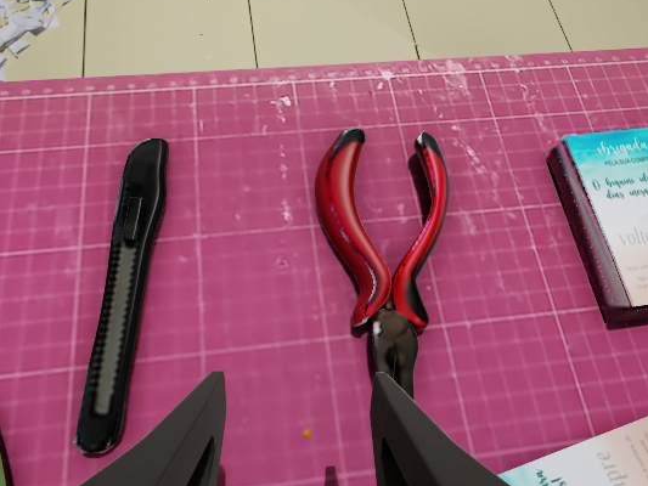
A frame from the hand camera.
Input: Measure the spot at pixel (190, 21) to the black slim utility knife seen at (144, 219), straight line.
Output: 1.232 m.
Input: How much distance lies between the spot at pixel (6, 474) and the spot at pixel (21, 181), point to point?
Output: 0.118 m.
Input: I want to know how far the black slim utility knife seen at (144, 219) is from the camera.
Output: 0.177 m.
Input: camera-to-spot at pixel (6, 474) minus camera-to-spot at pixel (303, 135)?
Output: -0.061 m.
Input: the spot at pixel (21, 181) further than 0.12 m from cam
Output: Yep.
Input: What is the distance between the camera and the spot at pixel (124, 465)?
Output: 0.063 m.
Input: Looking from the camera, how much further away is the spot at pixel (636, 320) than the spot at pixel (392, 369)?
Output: 0.026 m.
